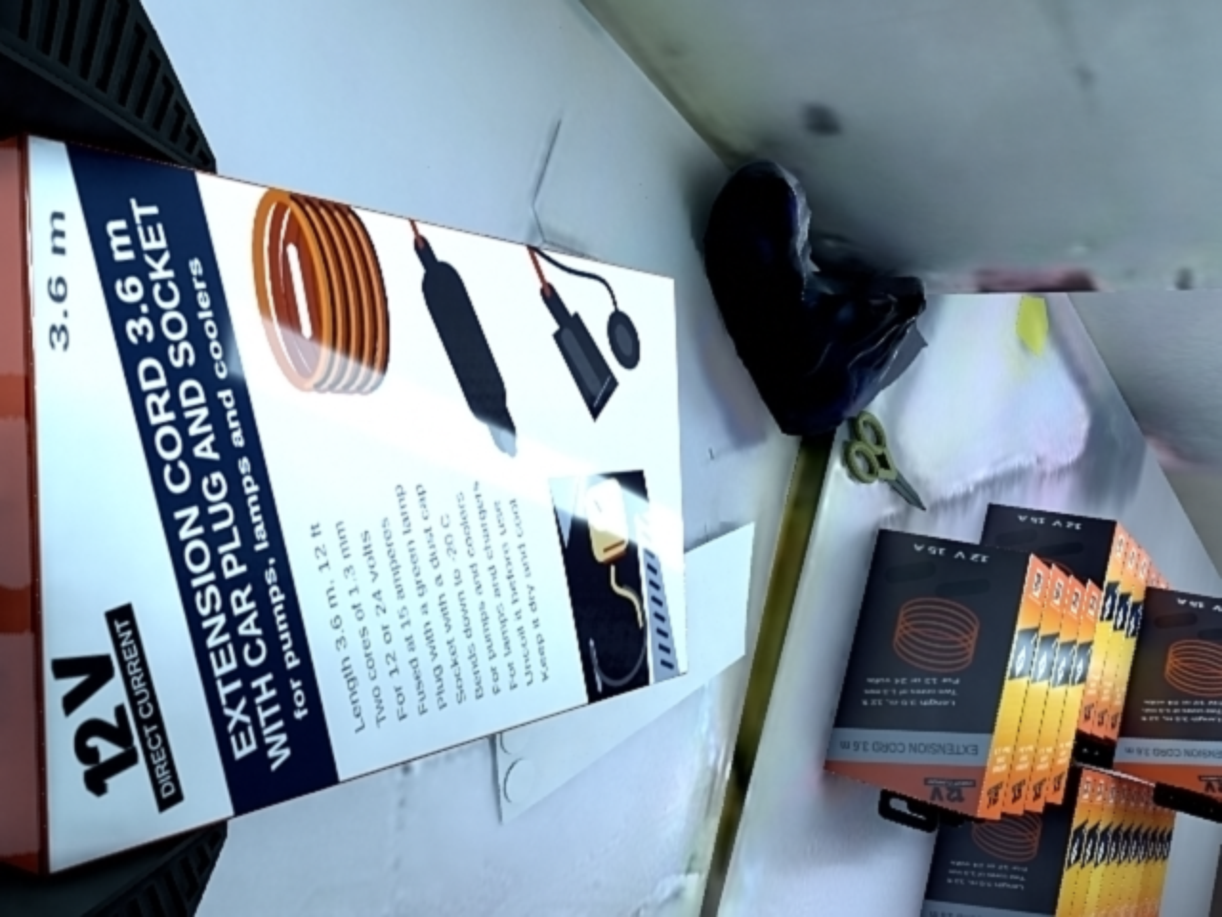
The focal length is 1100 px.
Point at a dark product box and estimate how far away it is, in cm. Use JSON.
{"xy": [894, 707], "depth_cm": 69.7}
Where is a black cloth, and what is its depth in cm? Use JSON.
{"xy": [755, 260], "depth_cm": 57.4}
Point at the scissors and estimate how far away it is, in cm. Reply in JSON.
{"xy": [892, 480], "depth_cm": 73.9}
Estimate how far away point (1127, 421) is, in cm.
128.6
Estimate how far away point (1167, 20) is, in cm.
40.6
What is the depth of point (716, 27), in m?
0.476
